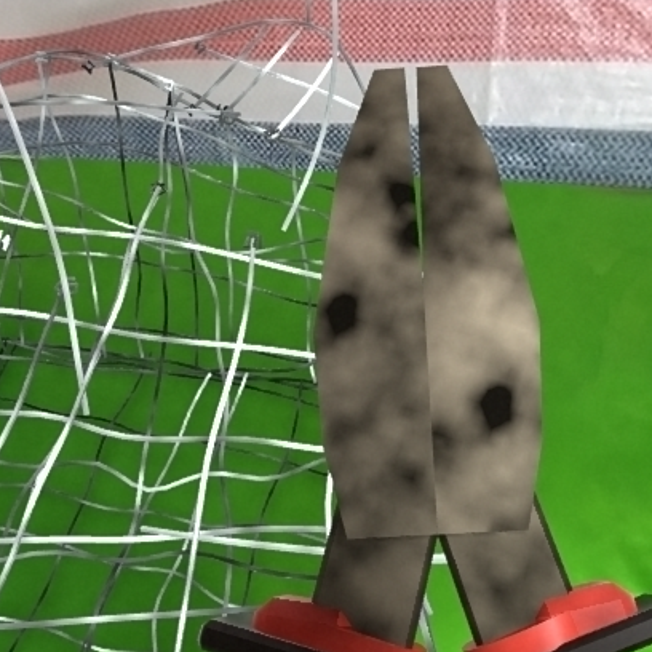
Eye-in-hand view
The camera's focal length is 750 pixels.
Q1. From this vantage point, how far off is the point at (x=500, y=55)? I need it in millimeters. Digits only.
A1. 689

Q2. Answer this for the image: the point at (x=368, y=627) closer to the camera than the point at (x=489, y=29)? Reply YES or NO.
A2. YES

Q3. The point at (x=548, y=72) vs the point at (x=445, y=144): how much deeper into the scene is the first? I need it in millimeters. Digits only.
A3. 579

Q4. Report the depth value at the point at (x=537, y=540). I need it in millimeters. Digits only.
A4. 81

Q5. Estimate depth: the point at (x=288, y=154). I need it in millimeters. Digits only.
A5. 830

